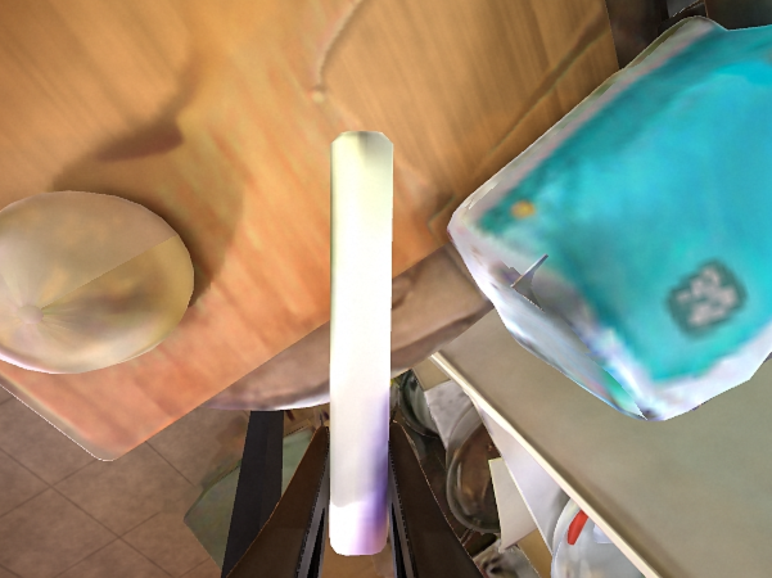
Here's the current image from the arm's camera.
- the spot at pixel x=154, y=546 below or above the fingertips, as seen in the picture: Below.
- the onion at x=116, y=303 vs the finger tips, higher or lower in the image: Higher.
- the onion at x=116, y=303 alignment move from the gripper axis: Left: 77 mm, up: 40 mm.
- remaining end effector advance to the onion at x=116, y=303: 15 mm.
